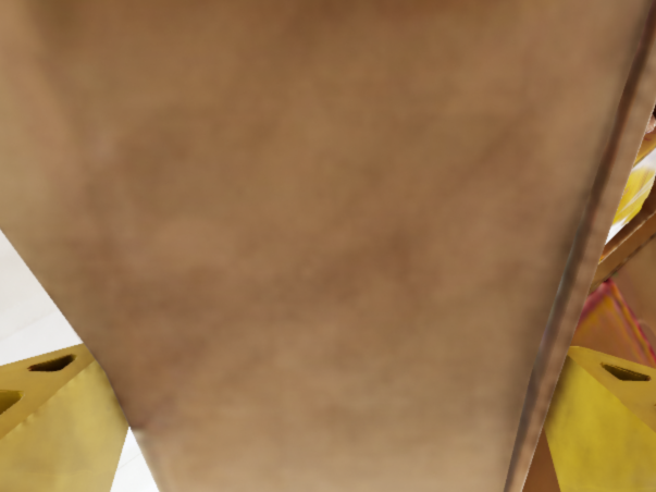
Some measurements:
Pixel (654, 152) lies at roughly 0.186m from the camera.
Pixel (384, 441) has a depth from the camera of 0.097m.
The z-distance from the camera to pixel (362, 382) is 0.088m.
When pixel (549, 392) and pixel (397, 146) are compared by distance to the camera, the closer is pixel (397, 146).
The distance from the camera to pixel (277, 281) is 0.073m.
